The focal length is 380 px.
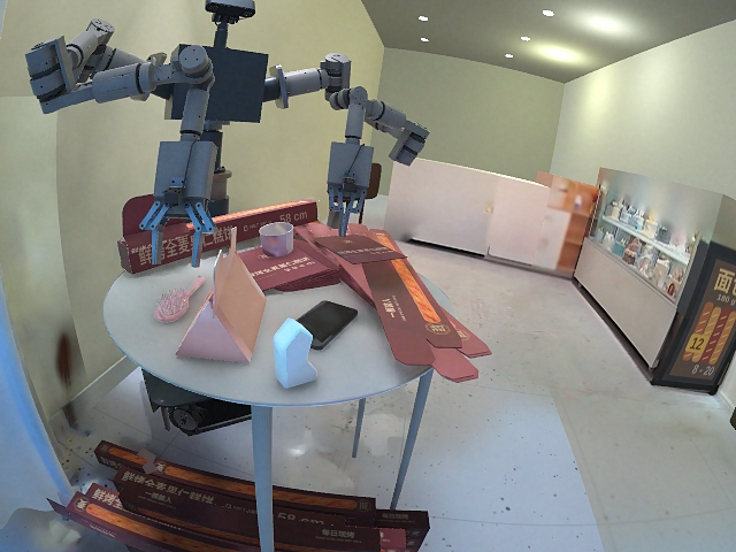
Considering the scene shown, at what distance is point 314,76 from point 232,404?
113.3cm

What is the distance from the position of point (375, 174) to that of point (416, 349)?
1799mm

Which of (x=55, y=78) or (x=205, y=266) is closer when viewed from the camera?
(x=55, y=78)

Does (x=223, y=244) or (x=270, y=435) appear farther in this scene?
(x=223, y=244)

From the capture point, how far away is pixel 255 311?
0.585 m

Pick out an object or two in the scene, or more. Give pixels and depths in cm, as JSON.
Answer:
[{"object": "long carton", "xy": [223, 521], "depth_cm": 64.4}, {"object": "pink hairbrush", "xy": [163, 314], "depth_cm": 53.2}, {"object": "long maroon packaging", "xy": [407, 343], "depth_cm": 51.7}, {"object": "light blue angular block", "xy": [297, 362], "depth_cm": 43.4}, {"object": "flat maroon card", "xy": [346, 245], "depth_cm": 90.9}]

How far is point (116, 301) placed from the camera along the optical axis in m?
0.557

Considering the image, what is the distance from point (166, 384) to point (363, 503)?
28.31 inches

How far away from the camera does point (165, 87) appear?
33.54 inches

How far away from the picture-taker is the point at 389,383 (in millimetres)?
486

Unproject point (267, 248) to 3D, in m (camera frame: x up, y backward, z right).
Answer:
(0.059, -0.796, -0.218)

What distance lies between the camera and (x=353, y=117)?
805mm

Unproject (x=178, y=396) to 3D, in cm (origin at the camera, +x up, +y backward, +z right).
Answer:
(-37.4, -103.0, -58.8)

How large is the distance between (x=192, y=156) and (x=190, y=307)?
250 mm

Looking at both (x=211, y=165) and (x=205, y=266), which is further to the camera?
(x=205, y=266)

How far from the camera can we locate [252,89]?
97.5cm

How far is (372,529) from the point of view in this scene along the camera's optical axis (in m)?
0.693

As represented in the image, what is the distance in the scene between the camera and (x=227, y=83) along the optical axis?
923mm
